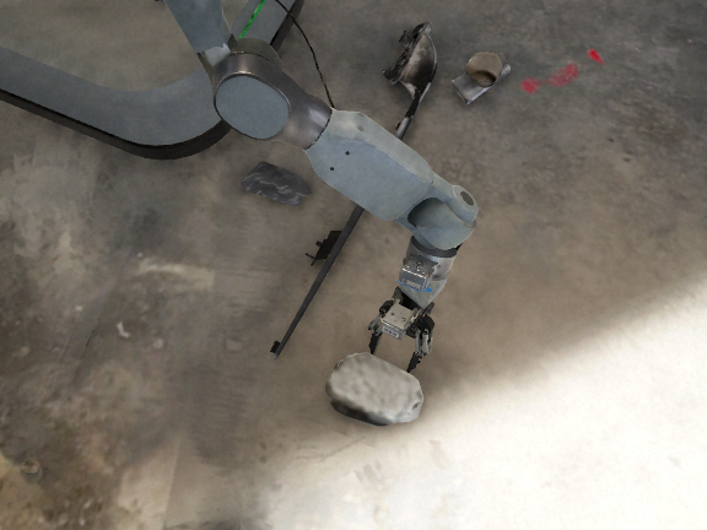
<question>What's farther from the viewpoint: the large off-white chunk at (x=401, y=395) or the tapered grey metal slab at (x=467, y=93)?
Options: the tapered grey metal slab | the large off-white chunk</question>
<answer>the tapered grey metal slab</answer>
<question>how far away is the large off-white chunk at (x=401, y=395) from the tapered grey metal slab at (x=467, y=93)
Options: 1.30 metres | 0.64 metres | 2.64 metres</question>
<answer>0.64 metres</answer>
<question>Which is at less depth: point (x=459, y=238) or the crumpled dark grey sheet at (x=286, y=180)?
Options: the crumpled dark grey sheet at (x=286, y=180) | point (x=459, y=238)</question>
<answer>point (x=459, y=238)</answer>
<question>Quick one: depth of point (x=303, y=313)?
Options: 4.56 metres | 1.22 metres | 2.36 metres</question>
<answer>1.22 metres</answer>
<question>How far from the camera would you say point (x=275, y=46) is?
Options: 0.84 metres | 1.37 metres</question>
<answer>1.37 metres</answer>
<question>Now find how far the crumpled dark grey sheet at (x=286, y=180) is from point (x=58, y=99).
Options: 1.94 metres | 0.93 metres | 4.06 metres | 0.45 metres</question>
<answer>0.45 metres</answer>
